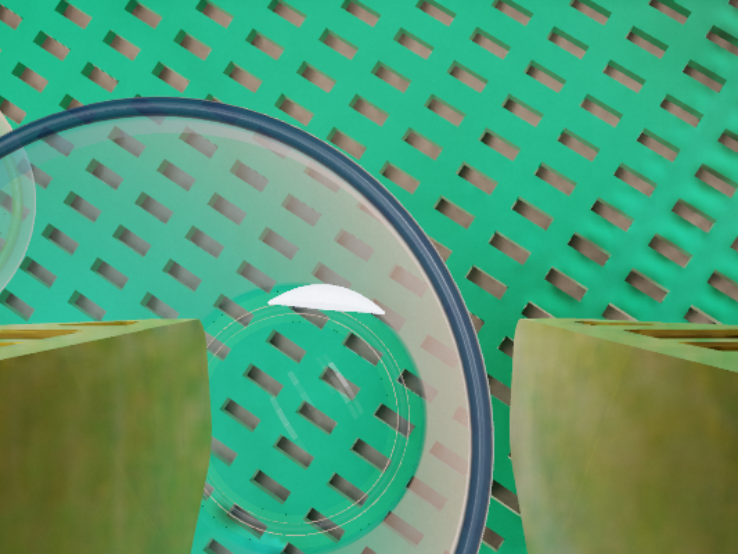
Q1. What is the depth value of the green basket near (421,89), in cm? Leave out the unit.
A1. 19.1

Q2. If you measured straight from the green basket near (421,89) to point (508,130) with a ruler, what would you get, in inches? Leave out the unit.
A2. 0.7

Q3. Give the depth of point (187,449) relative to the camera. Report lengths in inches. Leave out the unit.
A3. 3.6

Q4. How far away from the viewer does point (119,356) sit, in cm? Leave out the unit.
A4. 7.1

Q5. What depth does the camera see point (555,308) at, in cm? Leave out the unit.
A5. 18.3

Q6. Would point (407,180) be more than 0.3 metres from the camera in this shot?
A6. no

